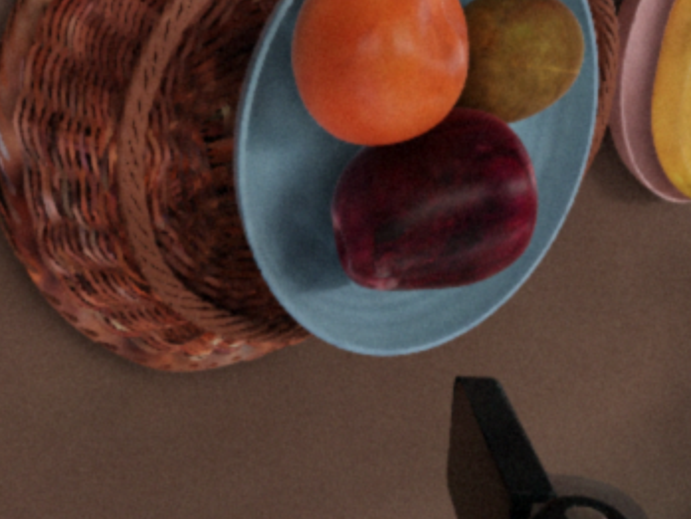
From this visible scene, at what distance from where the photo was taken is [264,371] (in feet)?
1.62

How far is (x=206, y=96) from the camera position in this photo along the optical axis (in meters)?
0.35

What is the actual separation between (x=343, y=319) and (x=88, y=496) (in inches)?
6.62

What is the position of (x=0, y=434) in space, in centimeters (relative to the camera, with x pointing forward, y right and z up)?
(40.7, -16.4, -8.4)

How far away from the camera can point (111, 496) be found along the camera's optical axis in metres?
0.46

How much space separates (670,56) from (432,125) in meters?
0.32

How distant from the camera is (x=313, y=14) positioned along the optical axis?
0.32m

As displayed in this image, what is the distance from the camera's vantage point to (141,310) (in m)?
0.39

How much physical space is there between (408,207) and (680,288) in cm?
44.8

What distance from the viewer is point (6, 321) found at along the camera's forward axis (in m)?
0.39

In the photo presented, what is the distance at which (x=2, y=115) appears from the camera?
0.35 metres

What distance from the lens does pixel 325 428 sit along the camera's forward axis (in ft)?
1.76

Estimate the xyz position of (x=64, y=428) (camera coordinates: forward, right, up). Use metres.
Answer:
(0.427, -0.139, -0.084)
